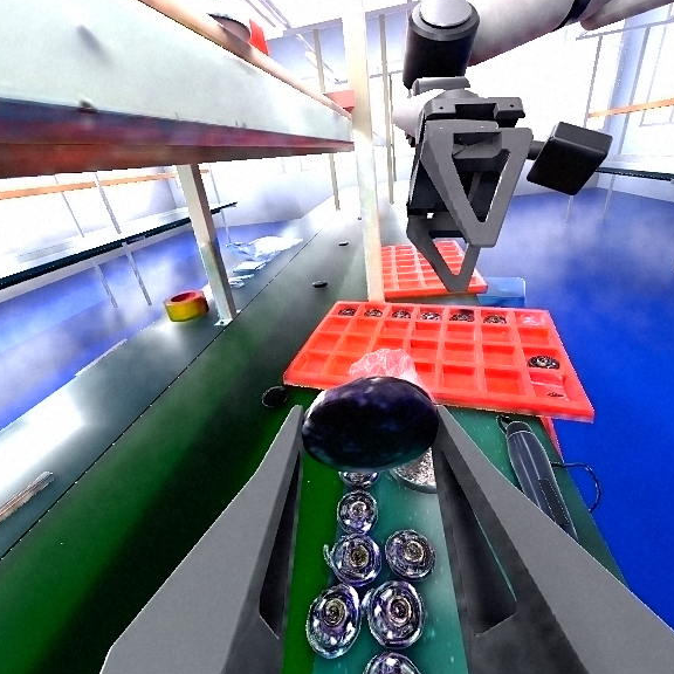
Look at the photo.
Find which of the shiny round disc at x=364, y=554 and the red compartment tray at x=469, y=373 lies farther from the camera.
the red compartment tray

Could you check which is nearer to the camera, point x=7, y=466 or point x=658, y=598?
point x=7, y=466

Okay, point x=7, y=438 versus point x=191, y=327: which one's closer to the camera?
point x=7, y=438

